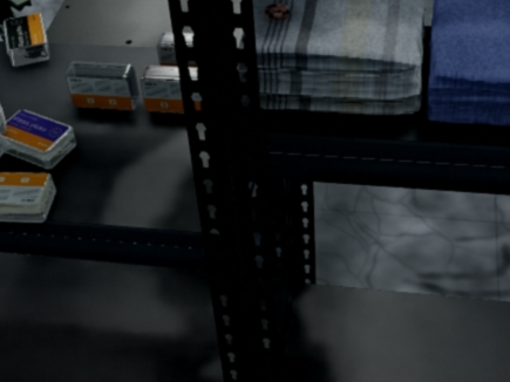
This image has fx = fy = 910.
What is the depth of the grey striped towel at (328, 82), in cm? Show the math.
Actual size ≈ 14.9 cm
Edges: (267, 92), (420, 69)
Apparent size = √((420 - 267)² + (92 - 69)²) = 155 px
Distance from the camera = focal length × actual size / apparent size = 910 × 14.9 / 155 = 87.5 cm
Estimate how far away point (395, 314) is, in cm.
150.8
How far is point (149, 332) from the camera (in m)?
1.51
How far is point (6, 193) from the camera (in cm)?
103.8
